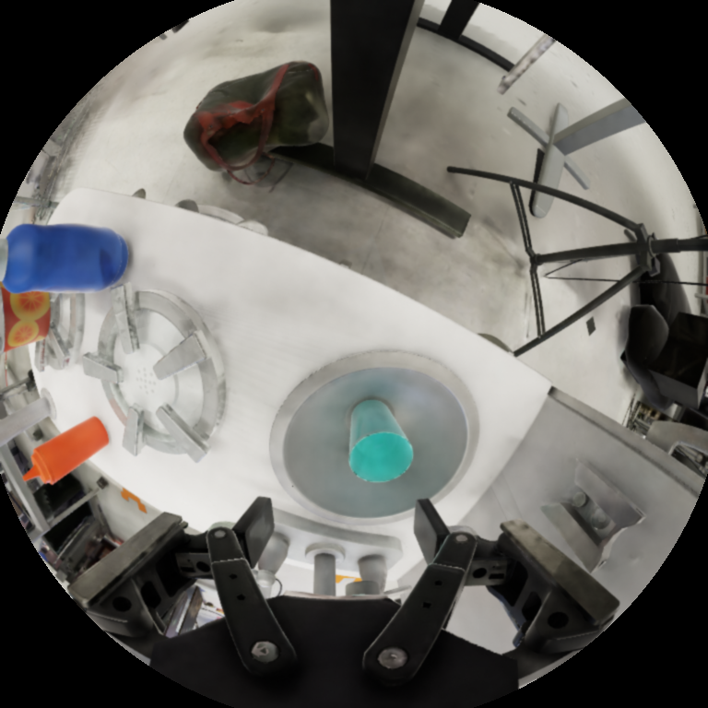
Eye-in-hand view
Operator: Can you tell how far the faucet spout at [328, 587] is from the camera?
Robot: approx. 15 centimetres
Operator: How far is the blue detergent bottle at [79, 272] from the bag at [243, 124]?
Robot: approx. 40 centimetres
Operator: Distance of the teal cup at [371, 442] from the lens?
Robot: approx. 23 centimetres
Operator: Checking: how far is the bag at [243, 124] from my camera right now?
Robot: approx. 29 centimetres
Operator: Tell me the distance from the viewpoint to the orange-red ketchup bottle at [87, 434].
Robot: approx. 14 centimetres
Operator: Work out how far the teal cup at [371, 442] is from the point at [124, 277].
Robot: approx. 26 centimetres
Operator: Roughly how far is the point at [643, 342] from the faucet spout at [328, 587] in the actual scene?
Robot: approx. 121 centimetres
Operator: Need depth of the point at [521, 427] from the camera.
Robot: approx. 19 centimetres
